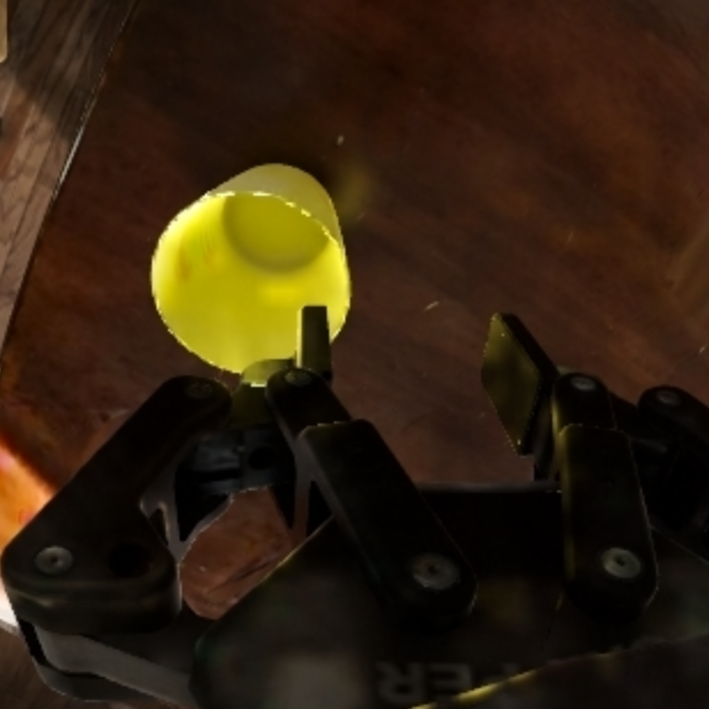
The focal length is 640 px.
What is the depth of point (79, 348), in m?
0.37
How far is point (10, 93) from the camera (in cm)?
103.9
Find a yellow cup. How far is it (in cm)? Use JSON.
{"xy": [291, 256], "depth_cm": 32.4}
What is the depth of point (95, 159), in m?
0.31
